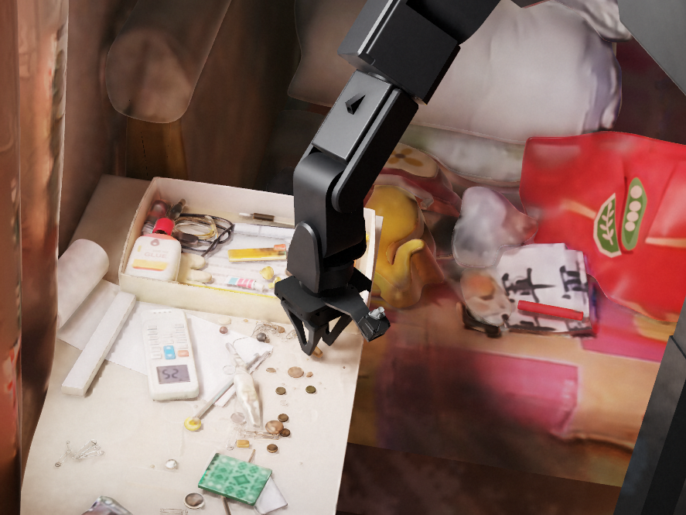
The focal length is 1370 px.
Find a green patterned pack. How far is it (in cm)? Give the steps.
Position in the image: (240, 485)
Edge pixels: (206, 469), (263, 488)
Apparent span = √((263 − 206)² + (488 − 469)²) = 60 px
Real span ≈ 6.7 cm
Distance from the camera = focal length × real span / apparent span = 1370 × 6.7 / 60 = 153.0 cm
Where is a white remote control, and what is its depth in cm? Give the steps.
Position in the image: (161, 338)
Edge pixels: (145, 356), (193, 351)
Apparent span = √((193 − 145)² + (356 − 351)²) = 48 px
Real span ≈ 5.6 cm
Distance from the camera = focal length × real span / apparent span = 1370 × 5.6 / 48 = 159.8 cm
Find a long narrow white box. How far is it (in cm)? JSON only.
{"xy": [117, 310], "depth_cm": 167.5}
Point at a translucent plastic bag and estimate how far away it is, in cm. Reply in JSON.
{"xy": [480, 232], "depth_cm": 235.1}
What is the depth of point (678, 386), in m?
1.38
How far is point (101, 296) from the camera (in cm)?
171.2
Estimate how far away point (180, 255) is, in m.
1.76
